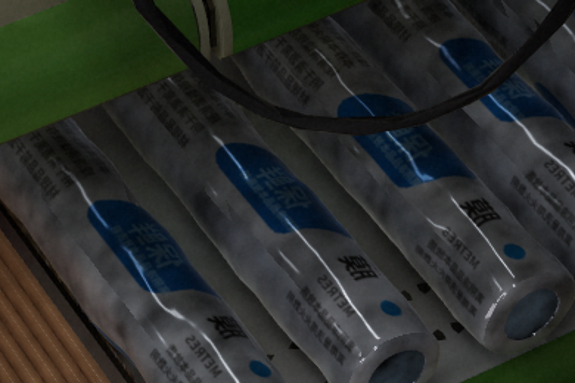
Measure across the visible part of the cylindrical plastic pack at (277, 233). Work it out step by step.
Real size ≈ 4.5 cm
Edges: (233, 270), (319, 199)
Apparent size = √((319 − 233)² + (270 − 199)²) = 112 px
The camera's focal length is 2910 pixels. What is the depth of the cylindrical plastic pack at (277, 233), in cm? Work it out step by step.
Distance from the camera = focal length × real size ÷ apparent size = 2910 × 4.5 ÷ 112 = 116.9 cm
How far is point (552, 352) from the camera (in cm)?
116.7
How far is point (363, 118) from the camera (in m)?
0.779
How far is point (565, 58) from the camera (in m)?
1.224
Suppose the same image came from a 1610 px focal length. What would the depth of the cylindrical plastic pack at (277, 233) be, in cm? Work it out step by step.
Distance from the camera = focal length × real size ÷ apparent size = 1610 × 4.5 ÷ 112 = 64.7 cm
